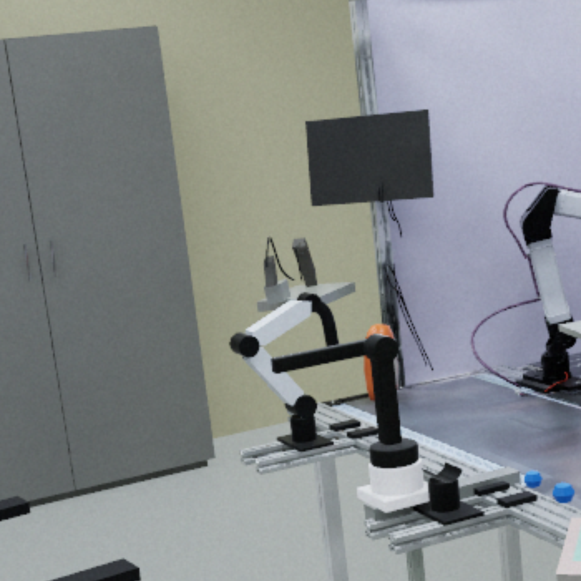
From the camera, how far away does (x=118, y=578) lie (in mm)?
2384

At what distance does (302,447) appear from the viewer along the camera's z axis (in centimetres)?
277.6

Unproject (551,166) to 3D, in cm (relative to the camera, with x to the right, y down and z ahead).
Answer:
(66.9, -31.6, 339.7)

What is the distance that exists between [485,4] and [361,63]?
37.9cm

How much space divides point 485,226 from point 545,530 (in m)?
1.30

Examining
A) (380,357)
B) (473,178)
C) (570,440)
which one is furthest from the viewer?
(473,178)

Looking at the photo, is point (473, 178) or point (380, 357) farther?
point (473, 178)

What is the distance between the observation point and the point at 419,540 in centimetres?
220.7

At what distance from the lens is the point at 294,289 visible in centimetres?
324.0

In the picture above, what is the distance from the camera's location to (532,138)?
11.040 feet

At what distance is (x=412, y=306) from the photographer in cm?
328.0

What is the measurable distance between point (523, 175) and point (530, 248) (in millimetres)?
402

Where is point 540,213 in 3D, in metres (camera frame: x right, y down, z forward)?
(0.563, -0.174, 2.986)

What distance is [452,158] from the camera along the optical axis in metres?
3.28

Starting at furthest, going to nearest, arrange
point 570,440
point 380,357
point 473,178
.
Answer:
1. point 473,178
2. point 570,440
3. point 380,357

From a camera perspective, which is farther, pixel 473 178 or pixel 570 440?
pixel 473 178

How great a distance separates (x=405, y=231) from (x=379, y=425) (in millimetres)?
1027

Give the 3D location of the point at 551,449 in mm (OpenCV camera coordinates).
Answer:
(515, 312, 2586)

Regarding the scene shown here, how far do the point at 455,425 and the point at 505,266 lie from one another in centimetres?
66.8

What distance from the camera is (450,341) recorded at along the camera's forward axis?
333.3 centimetres

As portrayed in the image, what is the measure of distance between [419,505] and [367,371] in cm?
82.8

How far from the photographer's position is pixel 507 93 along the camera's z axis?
3.32 meters
